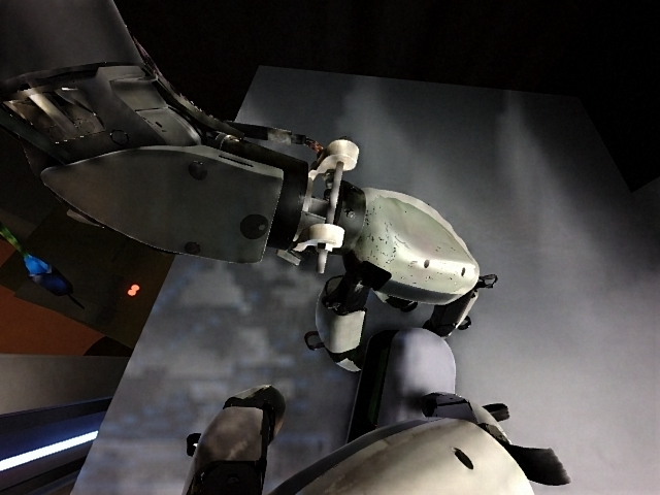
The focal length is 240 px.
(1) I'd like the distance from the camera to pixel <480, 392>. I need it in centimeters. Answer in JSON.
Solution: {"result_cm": 22.8}
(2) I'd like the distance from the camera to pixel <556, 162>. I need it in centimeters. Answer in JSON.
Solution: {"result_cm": 36.5}
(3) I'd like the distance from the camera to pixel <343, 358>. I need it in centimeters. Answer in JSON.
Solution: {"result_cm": 18.9}
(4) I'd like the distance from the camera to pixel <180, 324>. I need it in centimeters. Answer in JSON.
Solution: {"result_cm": 24.8}
